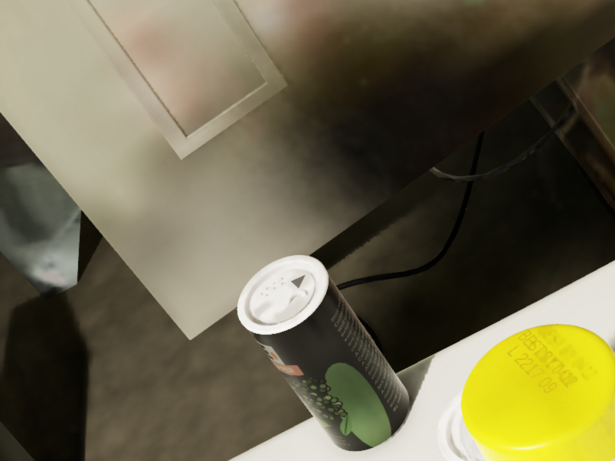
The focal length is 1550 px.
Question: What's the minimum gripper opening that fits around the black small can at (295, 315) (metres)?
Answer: 0.040

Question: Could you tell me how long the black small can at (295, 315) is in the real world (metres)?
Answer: 0.096

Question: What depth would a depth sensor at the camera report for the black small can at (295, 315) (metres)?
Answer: 0.642

